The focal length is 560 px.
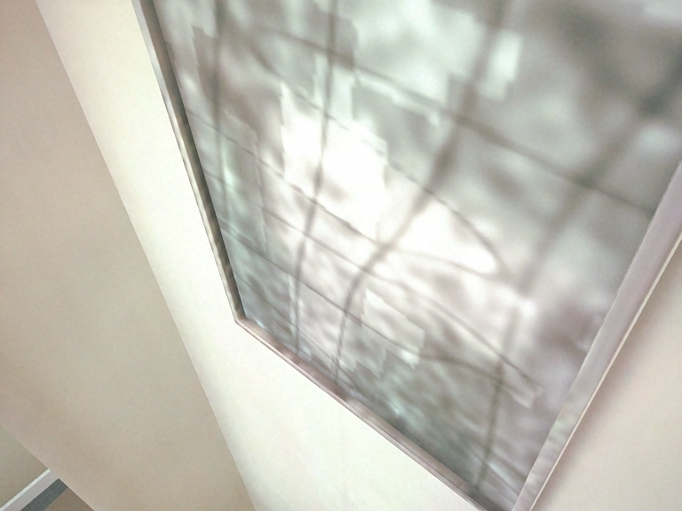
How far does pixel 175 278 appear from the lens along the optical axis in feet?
2.156

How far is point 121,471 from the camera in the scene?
873mm

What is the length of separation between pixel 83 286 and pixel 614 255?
588mm

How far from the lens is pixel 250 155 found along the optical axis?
328 mm

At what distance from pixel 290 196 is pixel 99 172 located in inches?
13.44

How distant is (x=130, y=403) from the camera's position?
2.645 ft

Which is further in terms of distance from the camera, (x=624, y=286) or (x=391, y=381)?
(x=391, y=381)

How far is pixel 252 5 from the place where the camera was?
248 mm

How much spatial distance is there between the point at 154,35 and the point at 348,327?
21.3 cm

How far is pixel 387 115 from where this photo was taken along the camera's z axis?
0.762 feet

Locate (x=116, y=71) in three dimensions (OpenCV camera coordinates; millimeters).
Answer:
(-172, -141, 428)

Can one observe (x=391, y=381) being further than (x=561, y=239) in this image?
Yes

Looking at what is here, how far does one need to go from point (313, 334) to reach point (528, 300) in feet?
0.705

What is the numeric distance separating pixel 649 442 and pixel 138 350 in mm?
656

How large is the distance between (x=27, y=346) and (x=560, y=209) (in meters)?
0.607

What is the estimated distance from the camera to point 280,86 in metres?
0.269

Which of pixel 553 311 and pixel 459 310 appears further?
pixel 459 310

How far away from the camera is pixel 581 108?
0.569 feet

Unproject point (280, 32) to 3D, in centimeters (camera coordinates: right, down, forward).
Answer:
(-2.7, -9.8, 24.6)

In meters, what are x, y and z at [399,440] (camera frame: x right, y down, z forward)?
(0.044, 0.139, 0.419)

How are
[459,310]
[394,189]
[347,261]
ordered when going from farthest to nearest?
[347,261] → [459,310] → [394,189]

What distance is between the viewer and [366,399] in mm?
430

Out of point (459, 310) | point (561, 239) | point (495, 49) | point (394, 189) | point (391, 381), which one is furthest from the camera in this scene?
point (391, 381)
